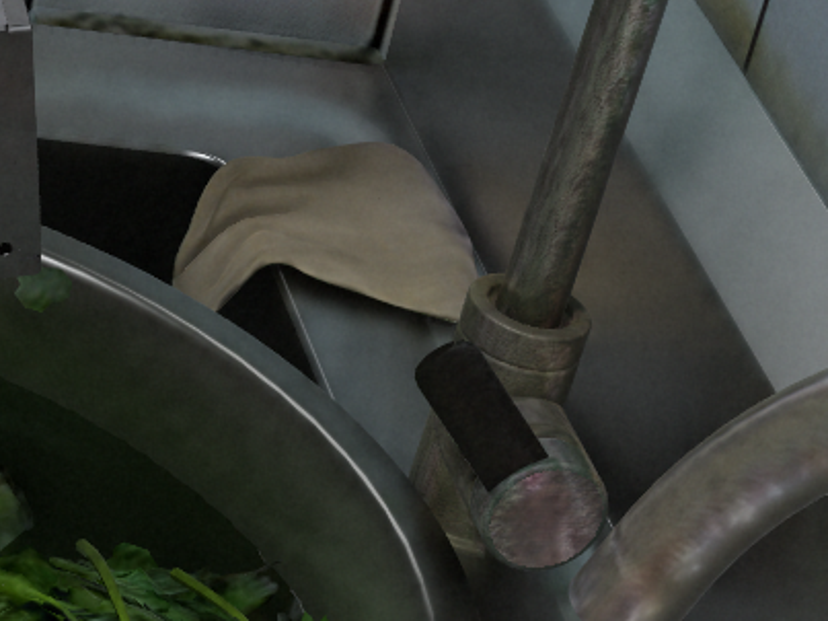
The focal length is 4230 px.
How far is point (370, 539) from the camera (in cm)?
138.6
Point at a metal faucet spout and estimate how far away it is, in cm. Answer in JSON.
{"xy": [611, 27], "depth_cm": 133.1}
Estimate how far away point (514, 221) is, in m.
1.55
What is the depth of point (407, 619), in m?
1.35
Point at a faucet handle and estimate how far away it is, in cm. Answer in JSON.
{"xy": [455, 364], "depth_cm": 132.5}
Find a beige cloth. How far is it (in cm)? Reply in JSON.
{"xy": [325, 227], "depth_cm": 157.5}
